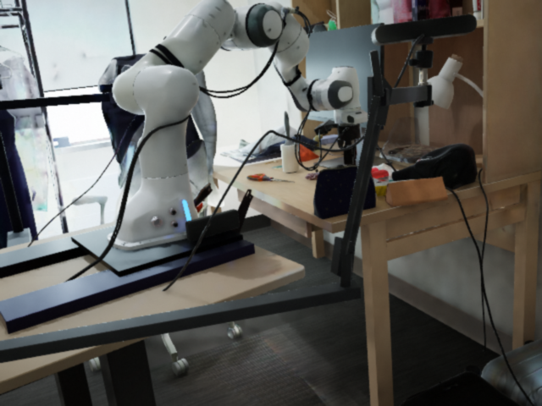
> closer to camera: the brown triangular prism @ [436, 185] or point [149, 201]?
Point [149, 201].
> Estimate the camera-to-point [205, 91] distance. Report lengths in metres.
1.32 m.
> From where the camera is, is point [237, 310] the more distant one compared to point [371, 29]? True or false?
False.
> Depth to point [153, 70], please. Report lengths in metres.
1.15 m.
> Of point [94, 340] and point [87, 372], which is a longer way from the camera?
Point [87, 372].
